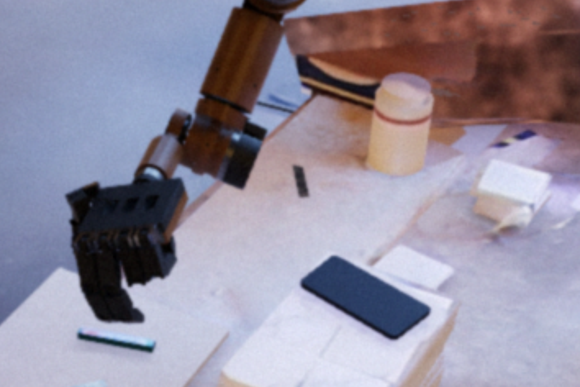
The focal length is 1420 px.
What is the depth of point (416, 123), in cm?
241.5
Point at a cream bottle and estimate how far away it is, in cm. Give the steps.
Pixel: (398, 158)
Edge pixels: (372, 129), (427, 137)
Apparent size = sqrt((427 - 372)^2 + (137 - 129)^2) = 56 px
Physical size: about 9.6 cm
Distance = focal length * physical size / apparent size = 1420 * 9.6 / 56 = 243.4 cm
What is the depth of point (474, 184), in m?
2.410
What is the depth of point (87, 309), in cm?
215.8
